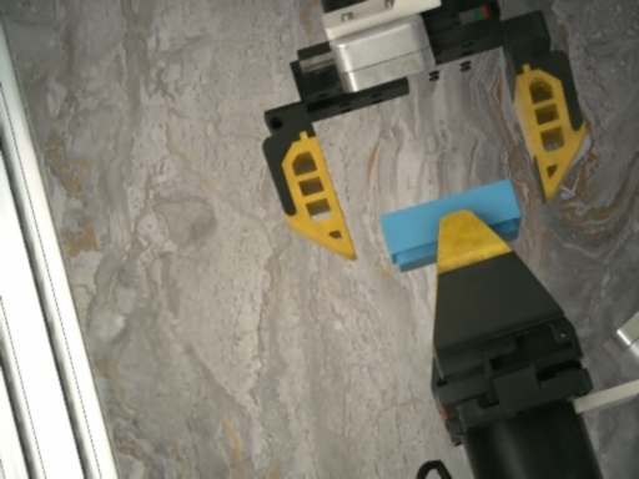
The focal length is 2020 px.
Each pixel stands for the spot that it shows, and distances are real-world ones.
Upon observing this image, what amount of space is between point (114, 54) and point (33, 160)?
7.6 centimetres

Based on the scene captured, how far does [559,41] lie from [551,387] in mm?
304

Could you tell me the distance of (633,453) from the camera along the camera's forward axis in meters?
1.10

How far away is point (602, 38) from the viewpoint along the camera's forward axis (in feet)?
3.73

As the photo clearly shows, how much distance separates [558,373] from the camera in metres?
0.90

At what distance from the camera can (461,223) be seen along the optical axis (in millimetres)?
930

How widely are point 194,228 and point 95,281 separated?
6.3 centimetres

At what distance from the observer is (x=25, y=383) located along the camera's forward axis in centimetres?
113.1

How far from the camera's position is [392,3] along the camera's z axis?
2.909 feet

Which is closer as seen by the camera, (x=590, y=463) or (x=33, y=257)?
(x=590, y=463)

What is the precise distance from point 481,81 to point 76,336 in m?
0.27

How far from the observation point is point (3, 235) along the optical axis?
1146mm

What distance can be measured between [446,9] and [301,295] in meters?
0.28

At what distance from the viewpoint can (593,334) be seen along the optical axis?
1110mm

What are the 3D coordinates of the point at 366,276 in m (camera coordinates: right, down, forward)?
(0.026, 0.020, 1.124)

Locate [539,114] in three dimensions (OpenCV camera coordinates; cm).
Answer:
(10.4, -5.9, 95.0)

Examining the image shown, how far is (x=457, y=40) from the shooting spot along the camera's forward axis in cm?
93.4

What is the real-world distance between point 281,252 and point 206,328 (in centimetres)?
6.0

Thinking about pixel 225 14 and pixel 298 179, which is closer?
pixel 298 179

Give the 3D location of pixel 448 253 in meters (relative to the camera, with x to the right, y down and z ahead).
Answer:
(0.058, 0.007, 0.915)
